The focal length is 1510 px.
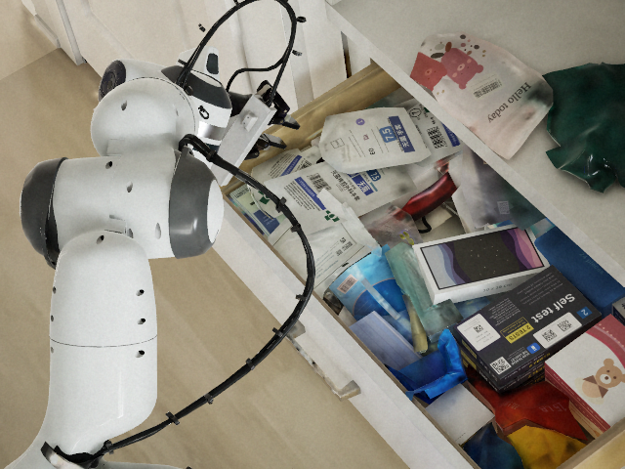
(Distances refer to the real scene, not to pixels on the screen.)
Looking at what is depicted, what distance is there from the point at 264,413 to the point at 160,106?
1.416 metres

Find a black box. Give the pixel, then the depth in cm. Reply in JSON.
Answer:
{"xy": [559, 319], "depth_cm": 207.2}

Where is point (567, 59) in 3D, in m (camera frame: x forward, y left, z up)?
(2.199, -0.373, 0.256)

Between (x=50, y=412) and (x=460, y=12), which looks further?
(x=460, y=12)

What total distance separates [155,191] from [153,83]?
0.171 meters

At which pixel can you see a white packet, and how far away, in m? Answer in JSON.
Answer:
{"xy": [362, 151], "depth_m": 2.317}

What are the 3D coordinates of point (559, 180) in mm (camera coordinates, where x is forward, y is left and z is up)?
(2063, -338, 74)

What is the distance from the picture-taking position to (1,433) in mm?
3013

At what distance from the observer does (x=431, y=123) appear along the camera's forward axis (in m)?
2.352

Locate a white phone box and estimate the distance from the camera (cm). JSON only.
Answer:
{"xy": [484, 271], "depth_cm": 214.0}

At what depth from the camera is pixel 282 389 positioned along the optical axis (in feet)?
9.854

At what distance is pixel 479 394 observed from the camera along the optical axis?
2.064m

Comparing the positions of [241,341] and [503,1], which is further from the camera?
[241,341]

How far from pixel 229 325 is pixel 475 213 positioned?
1.023 meters

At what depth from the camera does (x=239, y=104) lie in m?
2.139

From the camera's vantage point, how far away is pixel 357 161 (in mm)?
2303

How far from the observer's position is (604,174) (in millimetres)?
2042

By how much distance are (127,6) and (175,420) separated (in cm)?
161.4

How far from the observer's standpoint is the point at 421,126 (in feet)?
7.722
